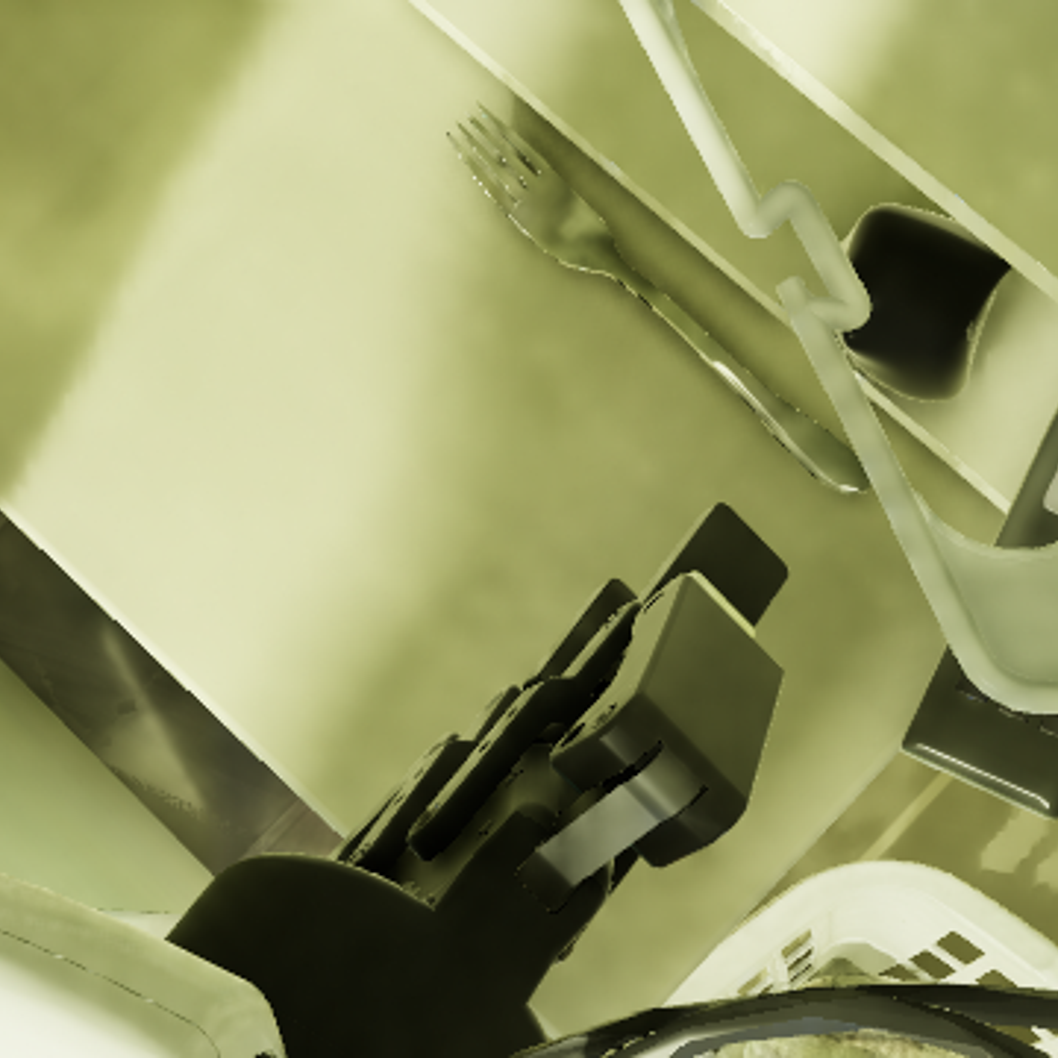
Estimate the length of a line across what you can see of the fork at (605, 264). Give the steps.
Actual size ≈ 17.7 cm
Opposite edges: (456, 123), (847, 493)
Size in the image = √((847 − 456)² + (493 − 123)²) = 538 px
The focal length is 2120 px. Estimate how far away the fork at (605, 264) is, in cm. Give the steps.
Depth = focal length × actual size ÷ size in the image = 2120 × 17.7 ÷ 538 = 69.7 cm
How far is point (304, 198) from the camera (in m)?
0.727
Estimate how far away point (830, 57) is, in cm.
51.0
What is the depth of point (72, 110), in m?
0.741
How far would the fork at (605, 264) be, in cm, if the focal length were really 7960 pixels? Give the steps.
Depth = focal length × actual size ÷ size in the image = 7960 × 17.7 ÷ 538 = 261.9 cm
